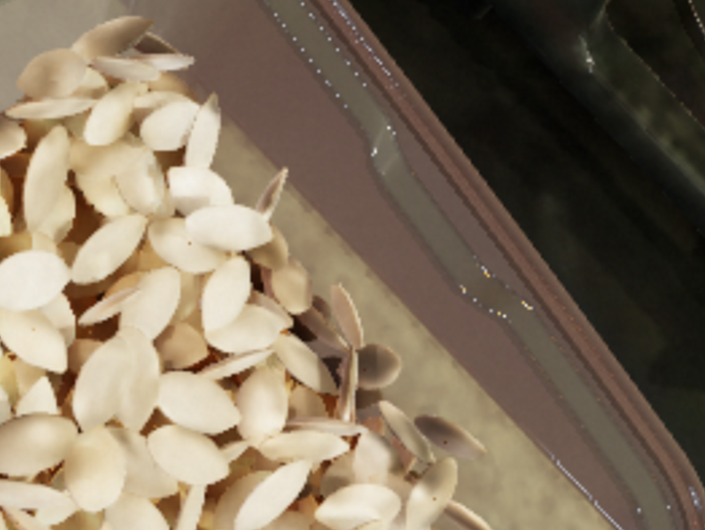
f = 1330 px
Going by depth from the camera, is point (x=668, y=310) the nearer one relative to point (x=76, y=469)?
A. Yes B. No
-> B.
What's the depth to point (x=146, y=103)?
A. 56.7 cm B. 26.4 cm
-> B.
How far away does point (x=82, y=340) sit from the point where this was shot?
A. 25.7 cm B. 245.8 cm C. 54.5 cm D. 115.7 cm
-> A.
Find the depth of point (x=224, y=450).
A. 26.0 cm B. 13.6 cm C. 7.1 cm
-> A.
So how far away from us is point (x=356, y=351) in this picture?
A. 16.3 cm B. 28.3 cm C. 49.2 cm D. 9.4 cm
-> B.
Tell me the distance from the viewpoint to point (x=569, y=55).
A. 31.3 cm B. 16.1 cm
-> A.
